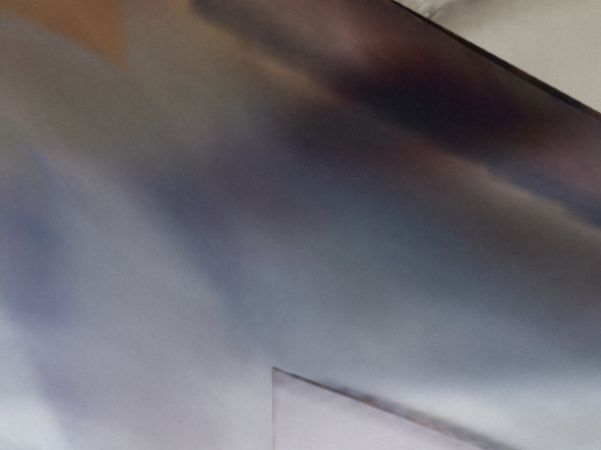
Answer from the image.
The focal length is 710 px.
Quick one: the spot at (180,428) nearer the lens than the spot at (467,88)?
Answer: Nope.
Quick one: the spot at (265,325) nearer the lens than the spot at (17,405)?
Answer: Yep.
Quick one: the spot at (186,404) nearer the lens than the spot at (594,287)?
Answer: Nope.
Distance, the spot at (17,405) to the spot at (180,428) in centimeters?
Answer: ~2.2 cm.
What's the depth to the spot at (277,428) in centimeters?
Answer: ~6.3 cm.
